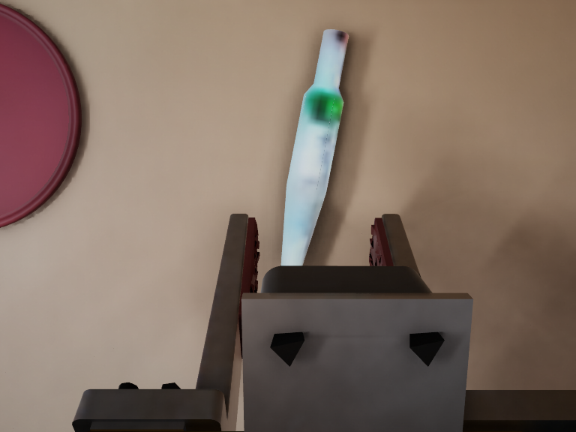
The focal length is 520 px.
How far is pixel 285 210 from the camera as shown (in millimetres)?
202

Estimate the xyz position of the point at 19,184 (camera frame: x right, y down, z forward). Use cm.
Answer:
(-10.8, -1.3, 20.7)

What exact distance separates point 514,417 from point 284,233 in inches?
4.82

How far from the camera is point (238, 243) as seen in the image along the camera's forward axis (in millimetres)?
143

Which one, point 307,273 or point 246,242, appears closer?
point 307,273

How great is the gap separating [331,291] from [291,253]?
0.133 meters

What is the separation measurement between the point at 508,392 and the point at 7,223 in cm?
19.2

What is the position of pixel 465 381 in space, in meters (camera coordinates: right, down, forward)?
(0.021, 0.020, 0.062)

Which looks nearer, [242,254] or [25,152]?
[242,254]

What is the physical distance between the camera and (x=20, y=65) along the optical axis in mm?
205

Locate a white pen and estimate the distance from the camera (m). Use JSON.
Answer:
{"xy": [299, 184], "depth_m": 0.196}

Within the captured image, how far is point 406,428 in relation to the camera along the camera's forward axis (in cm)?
6.4

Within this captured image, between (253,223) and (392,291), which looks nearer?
(392,291)

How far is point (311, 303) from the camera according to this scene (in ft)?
0.197

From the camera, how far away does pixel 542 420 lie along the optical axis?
8.9cm

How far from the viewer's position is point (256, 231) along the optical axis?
15.2 centimetres

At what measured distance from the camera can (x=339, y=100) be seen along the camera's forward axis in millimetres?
196
